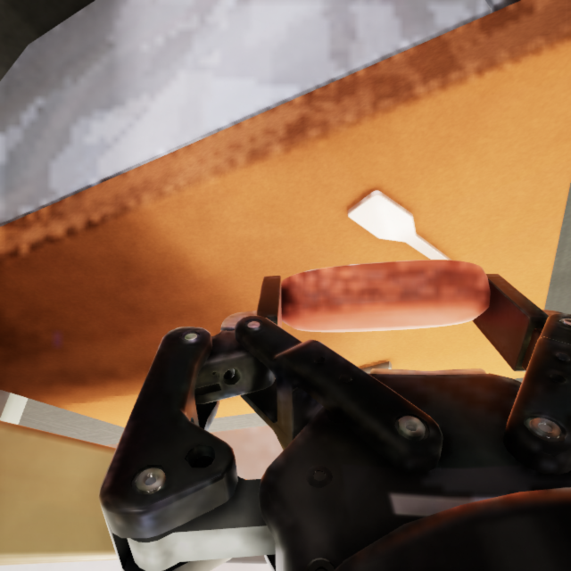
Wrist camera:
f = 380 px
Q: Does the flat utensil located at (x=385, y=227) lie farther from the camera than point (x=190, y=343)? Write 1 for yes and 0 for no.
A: 1
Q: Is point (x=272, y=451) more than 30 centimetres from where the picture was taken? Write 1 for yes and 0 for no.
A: 1
